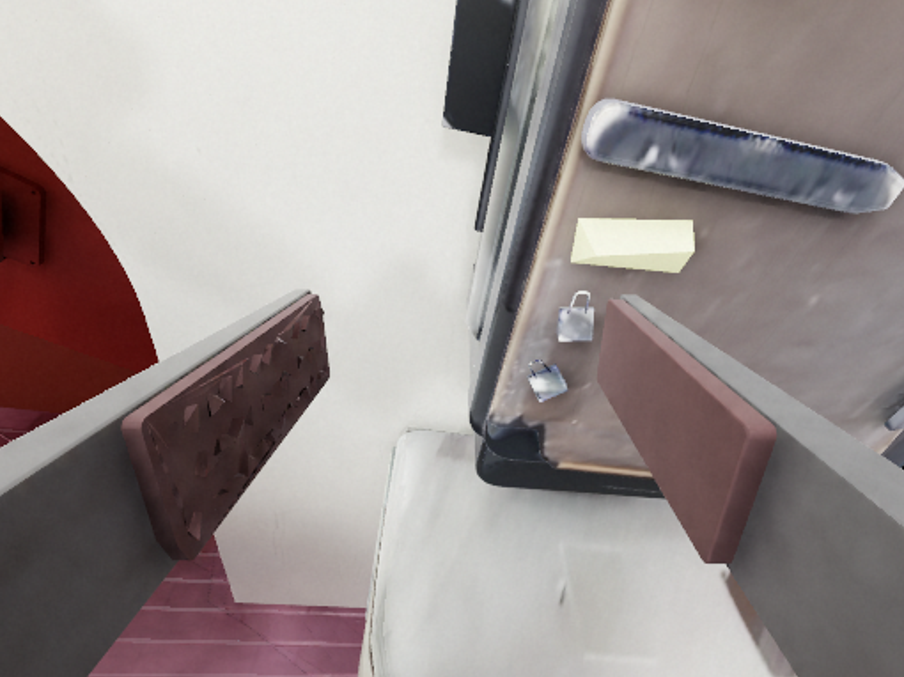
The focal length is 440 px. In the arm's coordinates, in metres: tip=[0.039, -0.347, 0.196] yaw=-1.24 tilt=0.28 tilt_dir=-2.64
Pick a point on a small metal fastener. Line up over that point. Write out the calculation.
Small metal fastener: at (569, 323)
Going straight down, the gripper lands at: (457, 118)
Gap right in the image ≈ 0.049 m
Gap up in the image ≈ -0.053 m
Image right, in the arm's axes = (cos(yaw), sin(yaw)) = (cos(-1.24), sin(-1.24)) = (0.325, -0.946)
Image up, in the arm's axes = (-sin(yaw), cos(yaw)) = (0.946, 0.325)
Move = gap right * image right + gap up * image up = 0.049 * (0.325, -0.946) + (-0.053) * (0.946, 0.325) = (-0.034, -0.064) m
Goal = tip + move = (0.039, -0.347) + (-0.034, -0.064) = (0.005, -0.411) m
Distance to move = sqrt((-0.034)^2 + (-0.064)^2) = 0.072 m
Lined up already (within 0.02 m)? 0.072 >= 0.02, so no
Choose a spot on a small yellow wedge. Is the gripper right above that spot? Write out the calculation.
Small yellow wedge: at (640, 252)
Going straight down, the gripper lands at: (457, 118)
Gap right in the image ≈ 0.070 m
Gap up in the image ≈ -0.015 m
Image right, in the arm's axes = (cos(yaw), sin(yaw)) = (cos(-1.24), sin(-1.24)) = (0.325, -0.946)
Image up, in the arm's axes = (-sin(yaw), cos(yaw)) = (0.946, 0.325)
Move = gap right * image right + gap up * image up = 0.070 * (0.325, -0.946) + (-0.015) * (0.946, 0.325) = (0.009, -0.071) m
Goal = tip + move = (0.039, -0.347) + (0.009, -0.071) = (0.048, -0.418) m
Distance to move = sqrt(0.009^2 + (-0.071)^2) = 0.072 m
Lined up (within 0.02 m)? 0.072 >= 0.02, so no
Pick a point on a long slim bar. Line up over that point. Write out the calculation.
Long slim bar: at (679, 151)
Going straight down, the gripper lands at: (457, 118)
Gap right in the image ≈ 0.075 m
Gap up in the image ≈ 0.020 m (measured in the arm's xy plane; from this camera angle, the point appears below the landing spot)
Image right, in the arm's axes = (cos(yaw), sin(yaw)) = (cos(-1.24), sin(-1.24)) = (0.325, -0.946)
Image up, in the arm's axes = (-sin(yaw), cos(yaw)) = (0.946, 0.325)
Move = gap right * image right + gap up * image up = 0.075 * (0.325, -0.946) + 0.020 * (0.946, 0.325) = (0.043, -0.064) m
Goal = tip + move = (0.039, -0.347) + (0.043, -0.064) = (0.082, -0.411) m
Distance to move = sqrt(0.043^2 + (-0.064)^2) = 0.077 m
Lined up already (within 0.02 m)? 0.077 >= 0.02, so no
